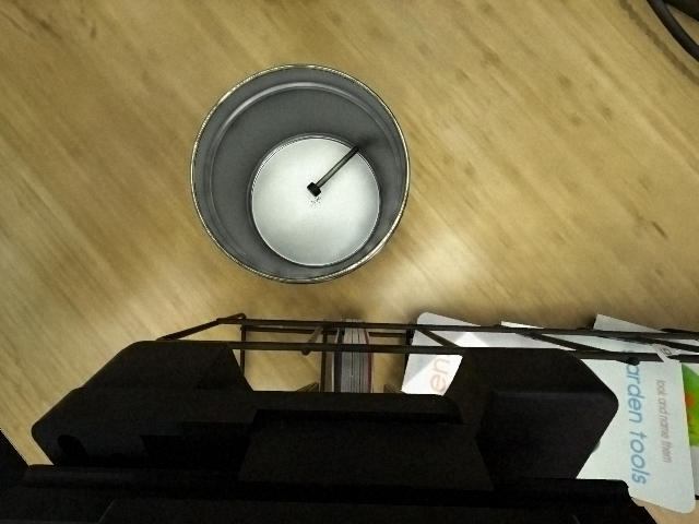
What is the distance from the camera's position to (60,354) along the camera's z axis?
22.4 cm

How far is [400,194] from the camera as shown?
0.148m

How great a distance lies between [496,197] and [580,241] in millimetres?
77

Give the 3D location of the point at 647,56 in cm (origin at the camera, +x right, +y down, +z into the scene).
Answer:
(24.6, -17.0, 22.6)

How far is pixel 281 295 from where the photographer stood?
22.4cm

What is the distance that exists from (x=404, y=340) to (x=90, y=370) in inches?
10.16

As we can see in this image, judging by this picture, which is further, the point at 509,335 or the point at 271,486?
the point at 509,335

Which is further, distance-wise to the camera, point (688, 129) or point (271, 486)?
point (688, 129)

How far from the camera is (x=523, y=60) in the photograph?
0.227 meters

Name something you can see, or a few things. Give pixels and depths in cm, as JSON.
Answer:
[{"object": "silver metal container", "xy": [269, 164], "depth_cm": 20.1}, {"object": "black wire rack", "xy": [582, 353], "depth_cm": 11.2}, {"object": "dark metallic rod", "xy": [314, 188], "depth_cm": 19.0}]

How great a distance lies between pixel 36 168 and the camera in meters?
0.229

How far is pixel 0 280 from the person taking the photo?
0.226m

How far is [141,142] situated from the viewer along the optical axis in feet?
0.750

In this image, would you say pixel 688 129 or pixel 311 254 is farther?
pixel 688 129

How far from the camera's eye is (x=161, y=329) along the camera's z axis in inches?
8.81

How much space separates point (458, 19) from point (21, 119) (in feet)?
1.236

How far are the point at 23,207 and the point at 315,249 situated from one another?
25.1 centimetres

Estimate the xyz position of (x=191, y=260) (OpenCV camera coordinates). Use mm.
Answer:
(-130, -1, 225)
